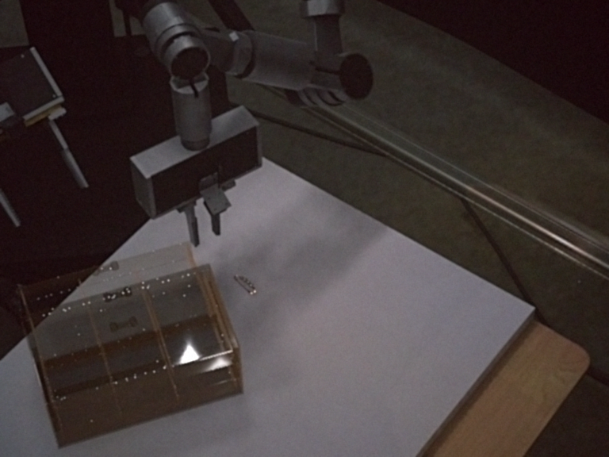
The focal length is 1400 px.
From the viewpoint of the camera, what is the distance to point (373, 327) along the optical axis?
1783 mm

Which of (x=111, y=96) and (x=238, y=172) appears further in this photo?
(x=111, y=96)

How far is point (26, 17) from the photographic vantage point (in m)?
2.25

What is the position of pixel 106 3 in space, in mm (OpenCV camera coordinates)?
(-319, -363, 2256)

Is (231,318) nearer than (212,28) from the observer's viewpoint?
Yes

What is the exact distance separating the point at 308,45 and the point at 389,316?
360mm

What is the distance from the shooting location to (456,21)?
2.77 meters

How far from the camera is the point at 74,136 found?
2.37 meters

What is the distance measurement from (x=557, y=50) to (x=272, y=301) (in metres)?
1.03

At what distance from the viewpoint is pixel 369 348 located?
69.36 inches

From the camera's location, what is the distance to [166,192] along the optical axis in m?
1.70

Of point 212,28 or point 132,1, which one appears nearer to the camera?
point 212,28

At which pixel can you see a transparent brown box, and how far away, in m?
(113, 351), 1.642 m

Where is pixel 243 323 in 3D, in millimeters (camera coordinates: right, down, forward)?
(-78, 121, 1790)

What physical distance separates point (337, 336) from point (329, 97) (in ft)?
1.01

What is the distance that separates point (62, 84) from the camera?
2371mm

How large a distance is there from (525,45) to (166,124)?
2.404ft

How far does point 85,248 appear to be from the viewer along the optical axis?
2211 mm
